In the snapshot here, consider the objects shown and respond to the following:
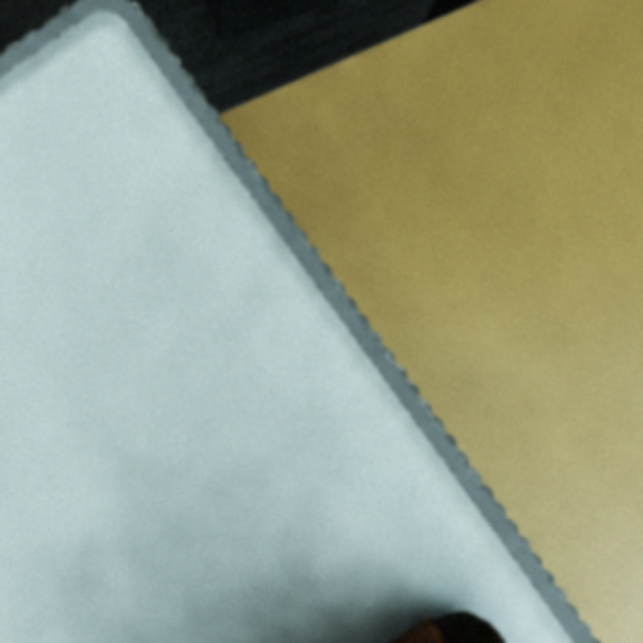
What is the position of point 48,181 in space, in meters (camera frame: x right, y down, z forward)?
(-0.081, -0.038, 0.176)

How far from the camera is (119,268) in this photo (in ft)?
0.573

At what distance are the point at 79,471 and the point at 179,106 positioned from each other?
109 millimetres

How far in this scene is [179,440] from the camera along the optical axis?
0.553ft

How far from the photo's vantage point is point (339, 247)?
35.1cm

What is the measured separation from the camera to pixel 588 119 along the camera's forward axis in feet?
1.262

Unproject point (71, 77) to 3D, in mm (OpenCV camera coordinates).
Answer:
(-75, -67, 182)

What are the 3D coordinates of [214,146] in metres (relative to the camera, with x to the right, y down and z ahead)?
(-0.034, -0.048, 0.185)

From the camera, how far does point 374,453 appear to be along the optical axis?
177mm

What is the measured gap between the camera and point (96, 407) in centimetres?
16.7

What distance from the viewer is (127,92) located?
184 millimetres

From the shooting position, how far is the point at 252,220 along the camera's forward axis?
0.600 feet

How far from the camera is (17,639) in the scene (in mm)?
152
